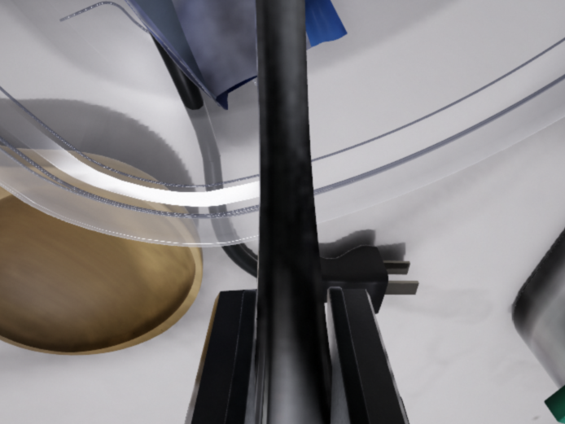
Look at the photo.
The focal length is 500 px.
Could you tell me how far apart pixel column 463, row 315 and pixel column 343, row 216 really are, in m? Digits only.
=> 0.091
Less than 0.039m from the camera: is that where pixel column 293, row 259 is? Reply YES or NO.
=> NO
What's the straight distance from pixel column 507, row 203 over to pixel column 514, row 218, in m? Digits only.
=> 0.010
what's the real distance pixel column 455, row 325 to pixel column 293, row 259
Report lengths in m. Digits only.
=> 0.197
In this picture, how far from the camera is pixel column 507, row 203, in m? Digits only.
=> 0.195
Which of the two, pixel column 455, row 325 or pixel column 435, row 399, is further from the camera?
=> pixel column 435, row 399
